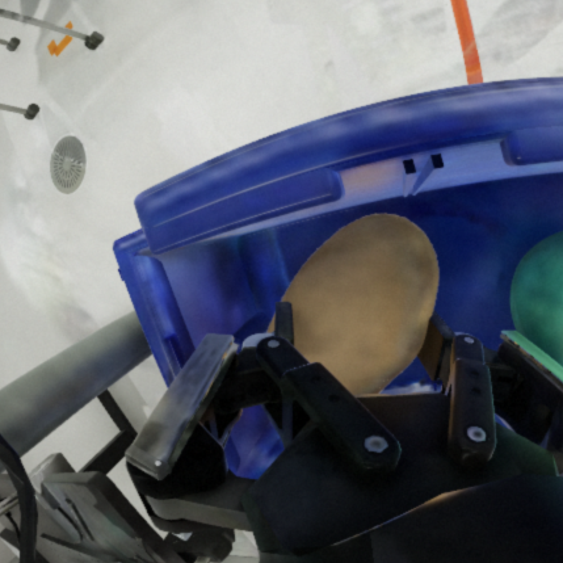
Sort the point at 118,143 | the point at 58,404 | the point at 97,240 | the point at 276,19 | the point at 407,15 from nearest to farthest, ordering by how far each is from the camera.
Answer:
1. the point at 58,404
2. the point at 407,15
3. the point at 276,19
4. the point at 118,143
5. the point at 97,240

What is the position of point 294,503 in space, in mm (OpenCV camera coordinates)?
(3, 44, 60)

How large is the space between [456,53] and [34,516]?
3.313 ft

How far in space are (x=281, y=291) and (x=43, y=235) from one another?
58.36 inches

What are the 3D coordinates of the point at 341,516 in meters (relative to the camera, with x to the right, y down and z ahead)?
(0.013, 0.045, 0.057)

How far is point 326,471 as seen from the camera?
0.224 ft

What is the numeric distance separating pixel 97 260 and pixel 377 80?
1095 millimetres

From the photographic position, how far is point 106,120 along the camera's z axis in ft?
3.323

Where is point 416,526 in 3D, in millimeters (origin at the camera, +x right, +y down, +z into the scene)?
(18, 30, 34)

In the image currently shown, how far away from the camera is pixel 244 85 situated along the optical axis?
857mm

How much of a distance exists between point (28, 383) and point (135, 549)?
37.6 cm

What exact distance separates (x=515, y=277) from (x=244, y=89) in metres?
0.914

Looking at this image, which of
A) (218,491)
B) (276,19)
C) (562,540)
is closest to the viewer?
(562,540)

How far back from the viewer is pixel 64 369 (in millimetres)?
113

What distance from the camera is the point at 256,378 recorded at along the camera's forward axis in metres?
0.114

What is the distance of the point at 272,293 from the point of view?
0.200 m

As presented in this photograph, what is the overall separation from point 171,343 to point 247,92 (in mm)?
904

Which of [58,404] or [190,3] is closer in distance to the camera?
[58,404]

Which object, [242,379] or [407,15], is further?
[407,15]

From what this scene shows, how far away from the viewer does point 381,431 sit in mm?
72

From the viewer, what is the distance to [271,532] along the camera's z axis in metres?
0.054

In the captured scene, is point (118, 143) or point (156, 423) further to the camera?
point (118, 143)

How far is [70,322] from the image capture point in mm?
1348
